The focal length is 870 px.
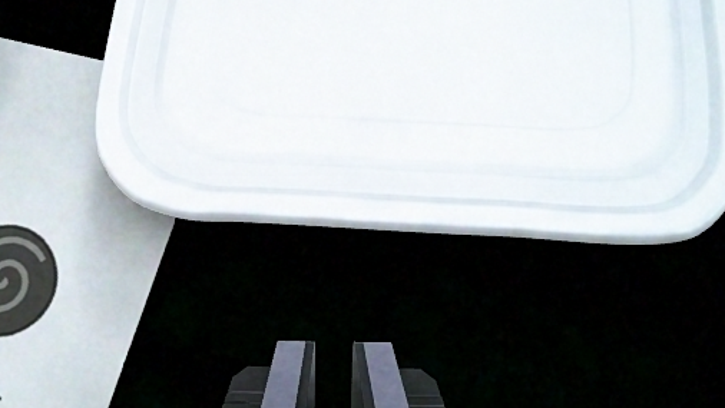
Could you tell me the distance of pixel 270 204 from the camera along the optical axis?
23.8 centimetres

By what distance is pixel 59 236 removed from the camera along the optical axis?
0.910ft

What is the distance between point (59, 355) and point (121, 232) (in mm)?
43

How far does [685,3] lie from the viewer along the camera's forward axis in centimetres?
27.0

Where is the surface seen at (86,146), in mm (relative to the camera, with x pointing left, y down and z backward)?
(93, -19, -289)

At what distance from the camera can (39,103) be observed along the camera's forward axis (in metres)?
0.295

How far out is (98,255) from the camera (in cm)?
27.5

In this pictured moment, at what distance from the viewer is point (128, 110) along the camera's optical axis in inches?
9.83

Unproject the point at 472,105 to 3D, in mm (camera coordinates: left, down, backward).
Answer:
(-32, -29, -253)

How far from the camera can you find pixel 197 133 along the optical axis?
9.67 inches

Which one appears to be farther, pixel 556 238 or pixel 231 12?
pixel 231 12

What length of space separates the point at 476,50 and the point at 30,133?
0.152 metres

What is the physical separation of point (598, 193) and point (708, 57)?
57 millimetres

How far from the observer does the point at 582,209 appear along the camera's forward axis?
241 millimetres

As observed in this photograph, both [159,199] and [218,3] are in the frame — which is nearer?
[159,199]

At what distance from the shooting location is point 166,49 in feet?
0.840

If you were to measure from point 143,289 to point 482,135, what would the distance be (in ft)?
0.379

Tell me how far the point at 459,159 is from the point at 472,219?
0.018 m

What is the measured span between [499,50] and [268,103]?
7.0 centimetres

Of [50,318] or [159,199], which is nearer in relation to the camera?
[159,199]

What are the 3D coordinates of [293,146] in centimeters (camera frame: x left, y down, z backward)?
(2.0, -1.6, -24.5)
